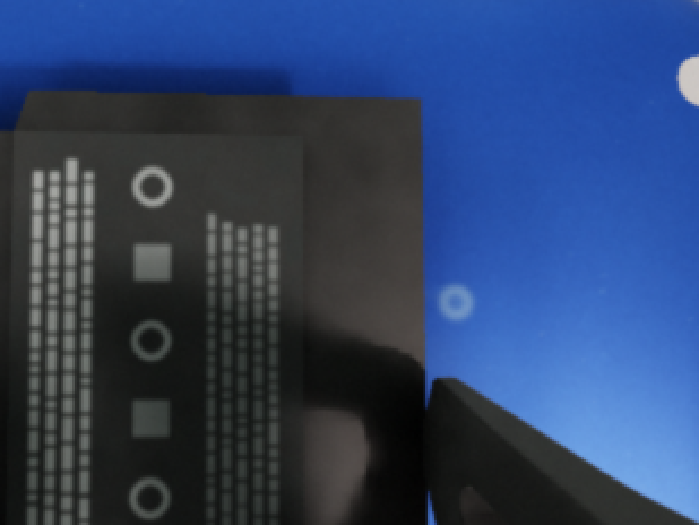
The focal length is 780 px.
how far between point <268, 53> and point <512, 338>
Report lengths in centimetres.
6.8 cm
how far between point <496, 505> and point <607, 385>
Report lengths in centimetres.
6.4 cm
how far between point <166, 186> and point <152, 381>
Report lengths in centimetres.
2.8 cm
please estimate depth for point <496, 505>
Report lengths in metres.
0.097 m
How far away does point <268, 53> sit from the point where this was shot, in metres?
0.141 m
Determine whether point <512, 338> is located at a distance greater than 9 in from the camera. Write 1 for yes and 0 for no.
0
